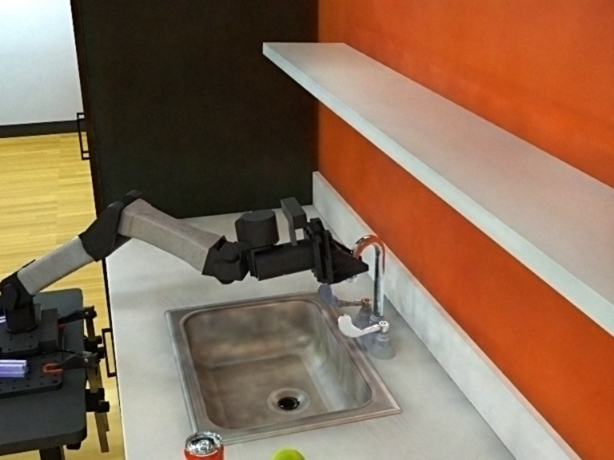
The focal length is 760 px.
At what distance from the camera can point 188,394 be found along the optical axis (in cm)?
138.5

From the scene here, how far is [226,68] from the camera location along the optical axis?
203.2 cm

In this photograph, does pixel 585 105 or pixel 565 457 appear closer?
pixel 585 105

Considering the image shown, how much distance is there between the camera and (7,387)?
4.830 ft

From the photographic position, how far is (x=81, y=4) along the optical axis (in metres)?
1.88

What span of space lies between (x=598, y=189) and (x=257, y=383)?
2.959 ft

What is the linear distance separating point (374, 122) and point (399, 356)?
53.3 centimetres

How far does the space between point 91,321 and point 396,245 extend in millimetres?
700

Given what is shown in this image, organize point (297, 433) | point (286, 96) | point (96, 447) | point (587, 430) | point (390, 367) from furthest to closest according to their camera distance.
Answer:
point (96, 447) > point (286, 96) > point (390, 367) > point (297, 433) > point (587, 430)

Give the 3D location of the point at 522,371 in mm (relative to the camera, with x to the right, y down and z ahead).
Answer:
(340, 224, 1208)

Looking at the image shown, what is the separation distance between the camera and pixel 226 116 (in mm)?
2082

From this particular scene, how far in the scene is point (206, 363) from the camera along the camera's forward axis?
66.00 inches

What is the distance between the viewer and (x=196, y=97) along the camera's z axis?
2040mm

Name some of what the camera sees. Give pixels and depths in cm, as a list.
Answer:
- faucet spout [378, 279]: 149.7 cm
- faucet handle [327, 289]: 156.0 cm

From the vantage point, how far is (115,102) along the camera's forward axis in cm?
198.7

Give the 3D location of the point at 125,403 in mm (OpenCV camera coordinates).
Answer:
(-325, 311, 1367)

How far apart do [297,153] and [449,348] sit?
91.9cm

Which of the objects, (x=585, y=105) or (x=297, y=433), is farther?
(x=297, y=433)
